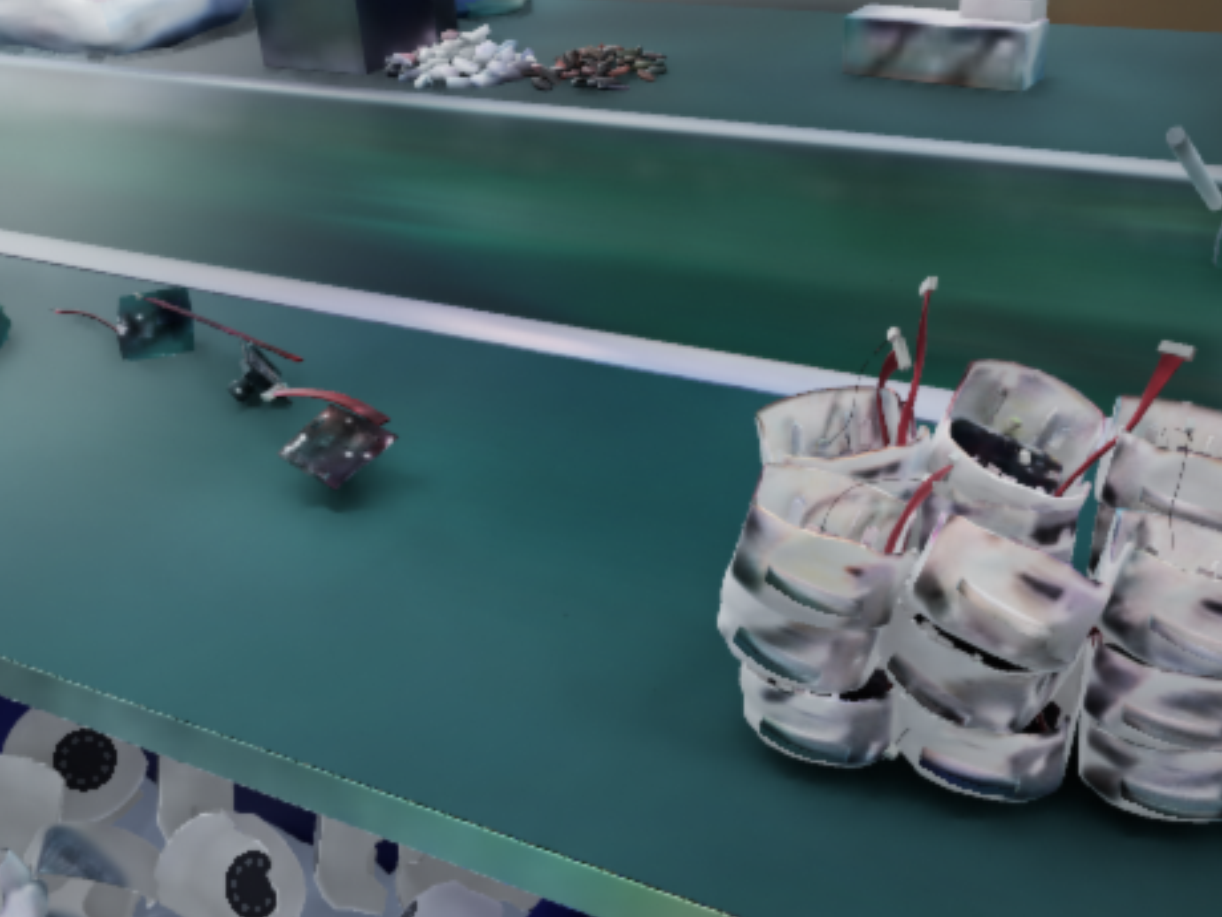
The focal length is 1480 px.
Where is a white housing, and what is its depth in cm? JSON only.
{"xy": [1018, 413], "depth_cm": 68.6}
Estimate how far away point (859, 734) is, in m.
0.602
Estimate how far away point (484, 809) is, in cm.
61.4
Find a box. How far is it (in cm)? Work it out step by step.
Position in the image: (957, 54)
Edges: (842, 38), (1046, 57)
Apparent size = √((1046 - 842)² + (57 - 38)²) = 205 px
Physical size ≈ 20.1 cm
Distance from the camera = focal length × physical size / apparent size = 1480 × 20.1 / 205 = 145.1 cm
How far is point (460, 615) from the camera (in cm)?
73.5
